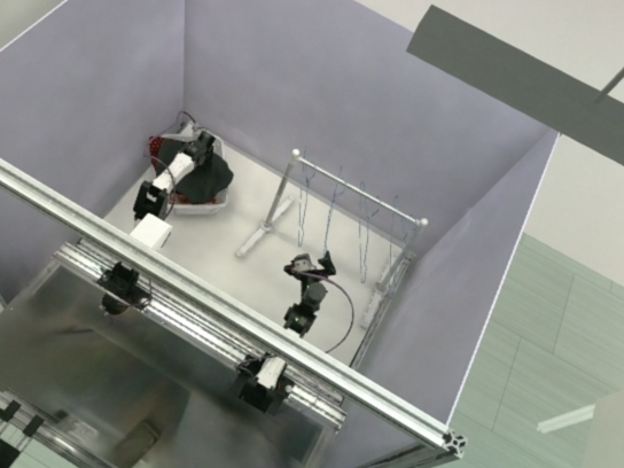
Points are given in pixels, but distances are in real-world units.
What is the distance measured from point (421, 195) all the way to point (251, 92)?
0.758 metres

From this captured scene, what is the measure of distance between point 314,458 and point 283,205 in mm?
997

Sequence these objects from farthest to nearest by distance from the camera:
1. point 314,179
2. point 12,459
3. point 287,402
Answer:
1. point 314,179
2. point 287,402
3. point 12,459

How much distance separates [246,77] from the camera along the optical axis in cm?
211.0

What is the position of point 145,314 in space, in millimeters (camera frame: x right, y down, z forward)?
(-602, 292, 1985)

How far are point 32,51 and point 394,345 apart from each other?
140.3 centimetres

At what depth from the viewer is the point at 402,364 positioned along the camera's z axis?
1.677 meters

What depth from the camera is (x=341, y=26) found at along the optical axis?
5.741ft

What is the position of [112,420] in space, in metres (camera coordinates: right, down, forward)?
(-0.651, 0.610, 1.786)

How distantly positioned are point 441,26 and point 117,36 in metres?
1.507

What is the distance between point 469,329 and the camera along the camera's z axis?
1291mm

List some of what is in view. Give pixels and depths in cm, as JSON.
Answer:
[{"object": "white plastic basket", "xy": [189, 208], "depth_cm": 213.7}, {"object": "clothes rack", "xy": [262, 229], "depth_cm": 225.6}]

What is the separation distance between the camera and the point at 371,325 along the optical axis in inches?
86.89

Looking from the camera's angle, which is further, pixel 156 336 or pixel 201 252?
pixel 201 252

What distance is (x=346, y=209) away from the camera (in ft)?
7.957

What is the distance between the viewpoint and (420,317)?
1.813 m

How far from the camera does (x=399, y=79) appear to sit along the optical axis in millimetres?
1794

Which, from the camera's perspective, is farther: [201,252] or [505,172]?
[201,252]
